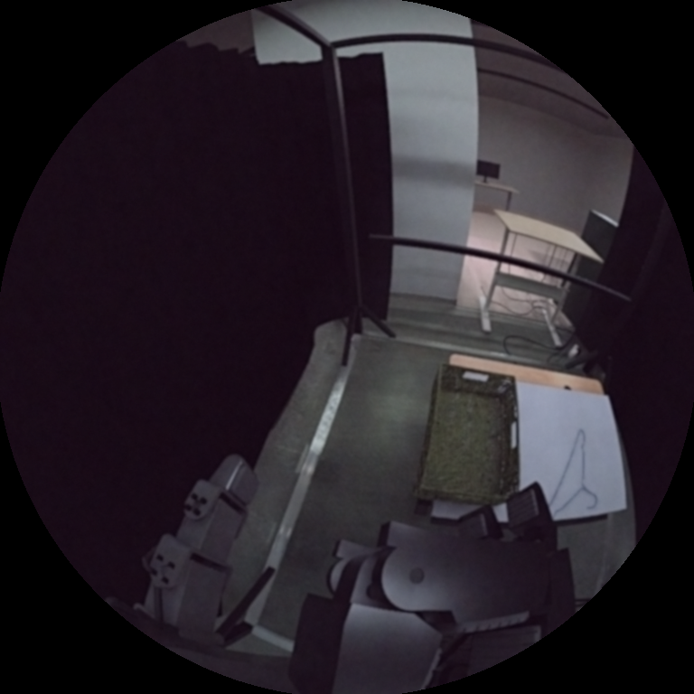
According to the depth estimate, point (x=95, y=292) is 368 millimeters from the camera.
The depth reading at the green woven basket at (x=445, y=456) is 603 millimeters.
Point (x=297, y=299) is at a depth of 1453 millimeters.
